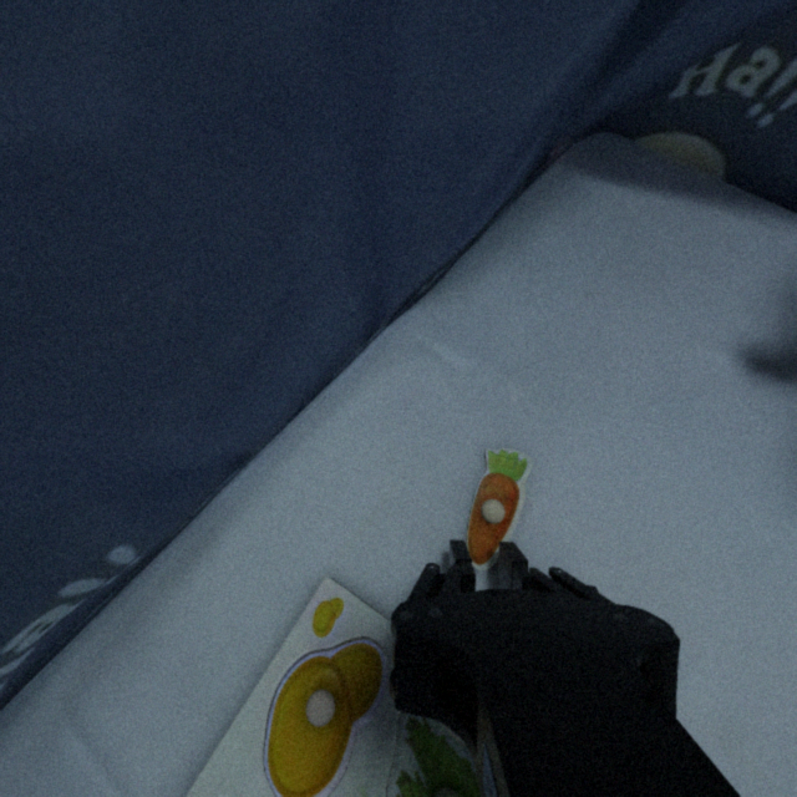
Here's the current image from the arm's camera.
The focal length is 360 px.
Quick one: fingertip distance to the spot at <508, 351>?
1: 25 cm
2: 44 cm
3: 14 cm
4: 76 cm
3
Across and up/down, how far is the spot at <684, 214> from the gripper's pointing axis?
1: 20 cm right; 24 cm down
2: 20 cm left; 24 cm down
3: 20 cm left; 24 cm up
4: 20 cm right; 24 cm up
4
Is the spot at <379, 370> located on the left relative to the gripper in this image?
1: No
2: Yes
2
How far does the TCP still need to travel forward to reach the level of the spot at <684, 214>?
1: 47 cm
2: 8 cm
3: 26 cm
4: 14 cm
4
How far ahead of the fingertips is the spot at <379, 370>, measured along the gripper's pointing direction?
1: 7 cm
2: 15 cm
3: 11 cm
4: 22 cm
1
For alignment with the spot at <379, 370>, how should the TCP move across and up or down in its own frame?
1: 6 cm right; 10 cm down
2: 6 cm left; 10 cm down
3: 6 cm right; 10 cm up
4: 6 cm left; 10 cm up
4
